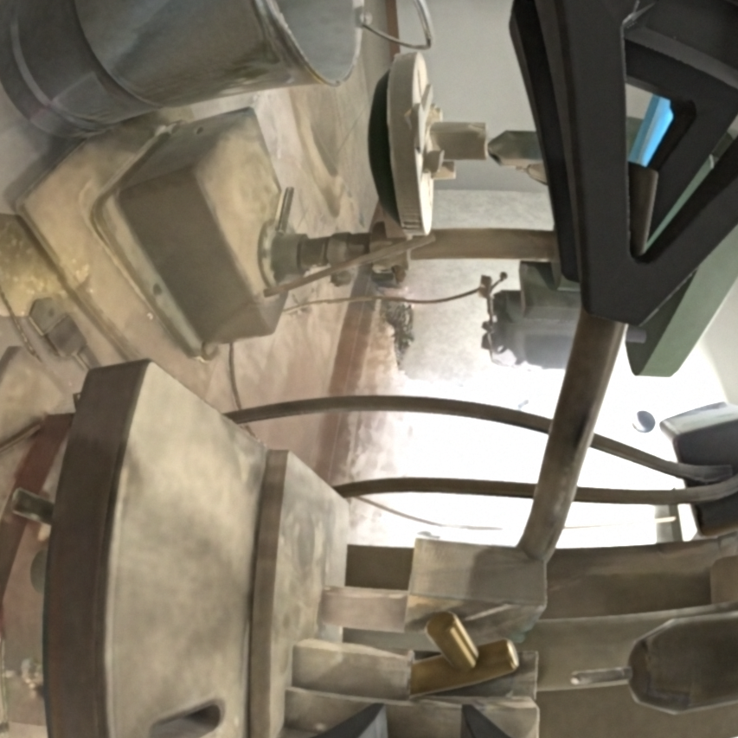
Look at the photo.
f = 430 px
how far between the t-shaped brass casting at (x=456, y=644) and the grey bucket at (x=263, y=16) Roughly 17.4 inches
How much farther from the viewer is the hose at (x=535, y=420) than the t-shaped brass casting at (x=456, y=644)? Roughly 5.7 inches
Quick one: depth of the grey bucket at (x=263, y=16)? Roughly 11.2 inches
